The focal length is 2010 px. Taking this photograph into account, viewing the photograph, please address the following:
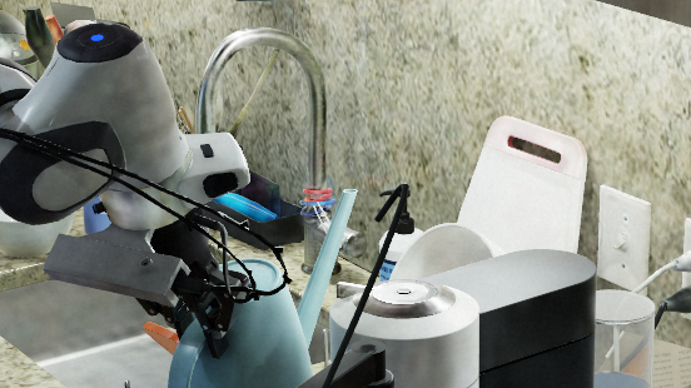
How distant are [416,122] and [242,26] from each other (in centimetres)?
43.8

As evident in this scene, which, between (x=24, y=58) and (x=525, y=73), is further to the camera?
(x=24, y=58)

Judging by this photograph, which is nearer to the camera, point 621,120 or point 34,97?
point 34,97

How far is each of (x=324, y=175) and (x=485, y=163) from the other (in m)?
0.348

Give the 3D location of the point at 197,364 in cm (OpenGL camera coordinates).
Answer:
(-14.1, -16.2, -190.7)

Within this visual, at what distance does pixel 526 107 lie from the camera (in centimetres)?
241.2

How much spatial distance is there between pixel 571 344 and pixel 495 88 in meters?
0.573

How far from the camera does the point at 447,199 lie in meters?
2.591

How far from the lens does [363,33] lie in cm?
267.9

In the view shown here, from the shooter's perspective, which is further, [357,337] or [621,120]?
[621,120]

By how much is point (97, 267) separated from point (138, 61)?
7.41 inches

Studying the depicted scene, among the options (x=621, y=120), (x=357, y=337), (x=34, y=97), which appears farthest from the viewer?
(x=621, y=120)

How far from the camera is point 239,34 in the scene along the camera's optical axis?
8.599 feet

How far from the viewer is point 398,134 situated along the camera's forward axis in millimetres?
2656

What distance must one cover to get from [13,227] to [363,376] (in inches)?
53.11

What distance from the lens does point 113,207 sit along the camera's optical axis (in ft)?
5.718

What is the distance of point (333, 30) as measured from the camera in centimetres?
274.0

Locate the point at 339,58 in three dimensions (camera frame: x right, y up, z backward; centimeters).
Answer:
(-0.8, 18.5, -274.0)

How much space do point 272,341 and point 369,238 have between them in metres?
0.877

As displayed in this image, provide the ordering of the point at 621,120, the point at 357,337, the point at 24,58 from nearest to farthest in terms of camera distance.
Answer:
the point at 357,337, the point at 621,120, the point at 24,58

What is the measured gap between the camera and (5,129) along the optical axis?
164.5 cm

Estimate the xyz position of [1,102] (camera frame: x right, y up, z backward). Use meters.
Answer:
(-0.287, 0.077, -1.679)

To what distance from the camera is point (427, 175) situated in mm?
2618
